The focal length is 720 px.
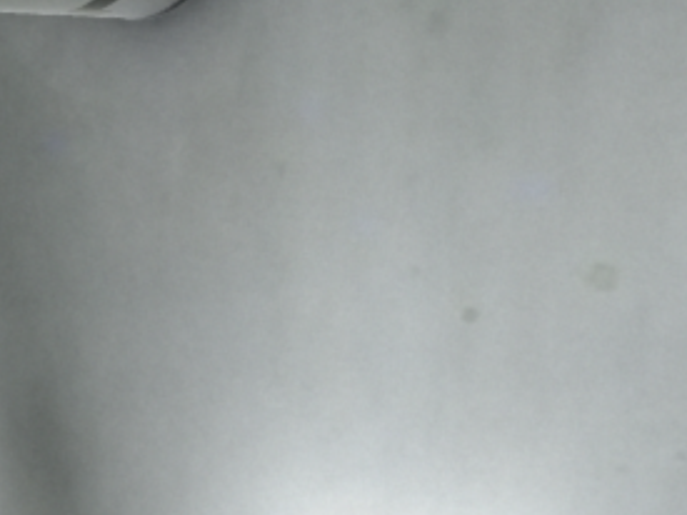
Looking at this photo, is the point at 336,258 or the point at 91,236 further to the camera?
the point at 91,236

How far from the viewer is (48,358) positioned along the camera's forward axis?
0.31m

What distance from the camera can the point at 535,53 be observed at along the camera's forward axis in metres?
0.21

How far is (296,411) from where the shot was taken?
270mm

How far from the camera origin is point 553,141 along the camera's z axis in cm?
21.6

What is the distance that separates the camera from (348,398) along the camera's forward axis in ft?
0.85

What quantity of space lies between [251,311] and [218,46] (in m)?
0.09

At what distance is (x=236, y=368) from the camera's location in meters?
0.27

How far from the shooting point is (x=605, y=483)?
23.4cm

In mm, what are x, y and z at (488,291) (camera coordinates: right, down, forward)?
(46, 12, 233)

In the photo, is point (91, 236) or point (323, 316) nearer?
point (323, 316)

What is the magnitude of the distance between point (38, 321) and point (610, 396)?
9.09 inches

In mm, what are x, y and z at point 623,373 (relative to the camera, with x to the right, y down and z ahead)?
(86, 37, 224)

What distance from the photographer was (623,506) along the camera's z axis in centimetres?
23.3

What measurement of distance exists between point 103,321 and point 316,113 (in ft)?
0.41

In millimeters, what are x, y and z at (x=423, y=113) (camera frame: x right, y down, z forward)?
(23, -41, 227)

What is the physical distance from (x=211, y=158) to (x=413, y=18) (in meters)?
0.08

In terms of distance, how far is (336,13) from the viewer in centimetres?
23.0

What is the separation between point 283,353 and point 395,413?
0.156 ft

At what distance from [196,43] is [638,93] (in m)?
0.14
